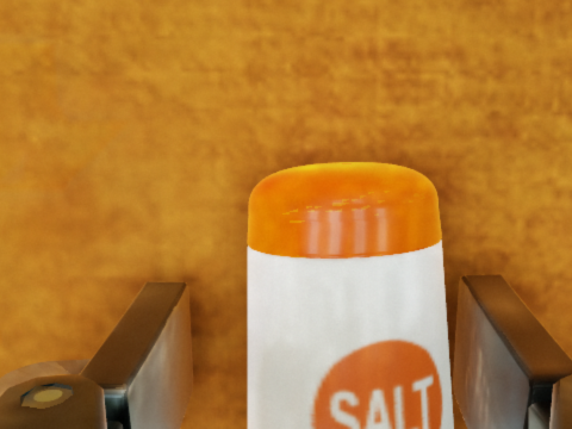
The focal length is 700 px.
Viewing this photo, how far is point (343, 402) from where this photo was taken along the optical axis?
0.305ft

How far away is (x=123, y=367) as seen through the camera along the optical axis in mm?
89

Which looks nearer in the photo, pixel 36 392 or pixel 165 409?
pixel 36 392

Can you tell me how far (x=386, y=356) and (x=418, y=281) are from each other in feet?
0.04

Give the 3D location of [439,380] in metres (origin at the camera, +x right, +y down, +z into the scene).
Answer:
(0.022, 0.024, 0.099)

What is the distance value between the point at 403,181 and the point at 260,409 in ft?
0.13

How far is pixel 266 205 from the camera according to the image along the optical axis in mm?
97

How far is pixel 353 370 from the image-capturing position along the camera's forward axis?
0.303 ft

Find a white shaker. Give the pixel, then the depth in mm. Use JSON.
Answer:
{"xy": [384, 316], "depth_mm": 92}

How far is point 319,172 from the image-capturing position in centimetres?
9.7

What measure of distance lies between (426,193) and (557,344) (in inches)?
1.05

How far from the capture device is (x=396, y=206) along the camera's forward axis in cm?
9.2

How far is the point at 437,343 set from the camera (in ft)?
0.32

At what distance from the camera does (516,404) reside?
0.287 feet

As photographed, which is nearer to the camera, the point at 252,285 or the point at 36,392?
the point at 36,392

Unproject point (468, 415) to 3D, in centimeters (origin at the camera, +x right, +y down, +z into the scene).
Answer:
(3.0, 3.3, 11.1)
